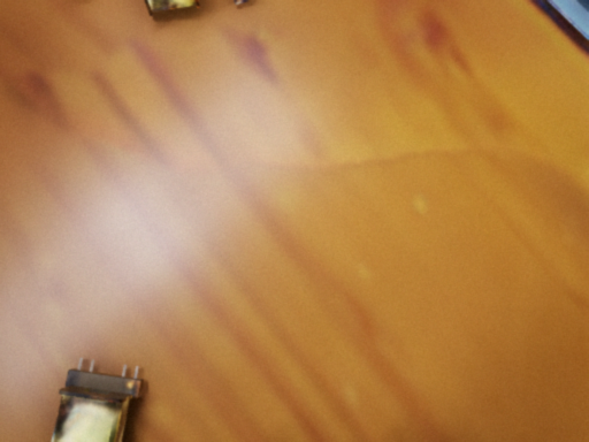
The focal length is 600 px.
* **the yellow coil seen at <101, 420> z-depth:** 5.0 in.
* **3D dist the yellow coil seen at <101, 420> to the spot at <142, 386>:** 0.6 in.
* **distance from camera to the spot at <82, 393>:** 5.1 in.
